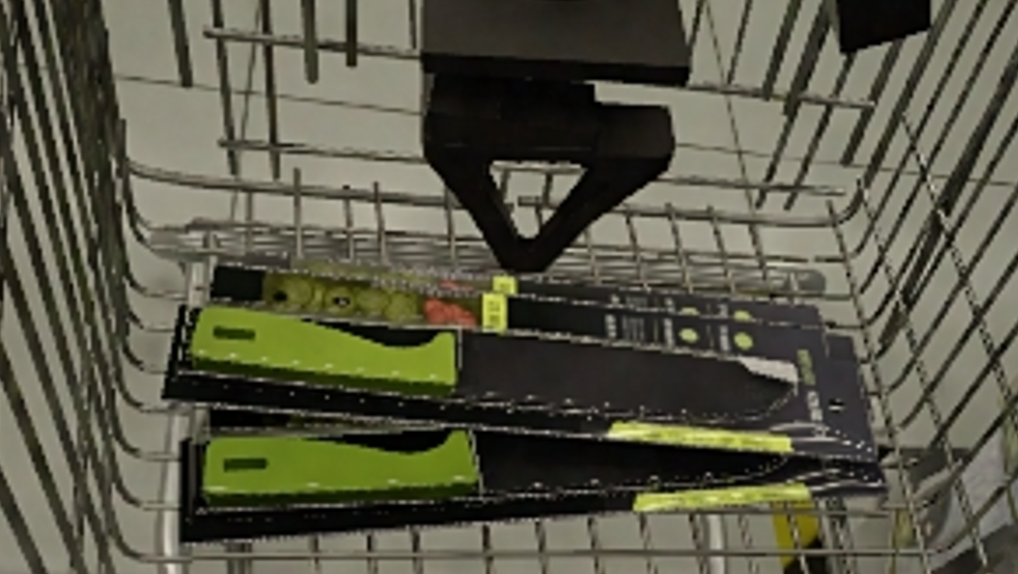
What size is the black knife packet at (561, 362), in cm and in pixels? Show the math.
Actual size ≈ 32.9 cm
Edge pixels: (175, 331), (863, 388)
Size in the image = √((863 - 175)² + (388 - 331)²) = 690 px
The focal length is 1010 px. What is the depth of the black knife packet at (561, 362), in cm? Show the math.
Distance = focal length × actual size / size in the image = 1010 × 32.9 / 690 = 48.2 cm
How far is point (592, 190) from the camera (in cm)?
29.2
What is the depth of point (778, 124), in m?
1.336
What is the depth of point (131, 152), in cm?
108.7
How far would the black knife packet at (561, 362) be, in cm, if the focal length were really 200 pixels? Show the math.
Distance = focal length × actual size / size in the image = 200 × 32.9 / 690 = 9.5 cm
